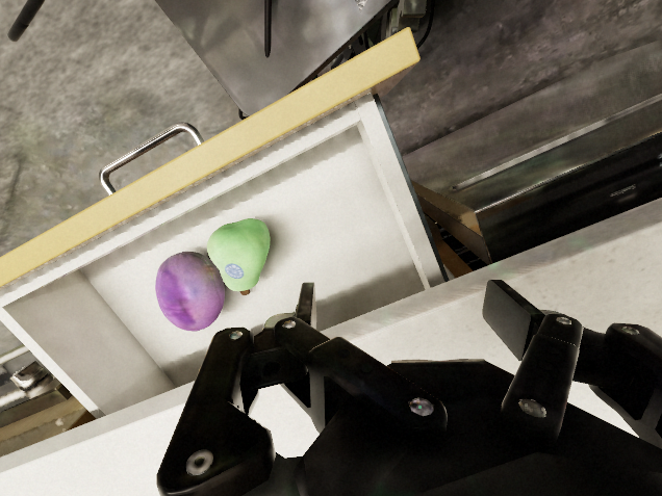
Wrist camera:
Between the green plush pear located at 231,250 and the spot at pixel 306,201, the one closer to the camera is the green plush pear located at 231,250.
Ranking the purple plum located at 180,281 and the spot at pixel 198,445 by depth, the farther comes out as the purple plum located at 180,281.
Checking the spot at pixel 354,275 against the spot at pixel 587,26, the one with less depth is the spot at pixel 354,275.
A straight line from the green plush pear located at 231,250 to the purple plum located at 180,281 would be seven centimetres long.
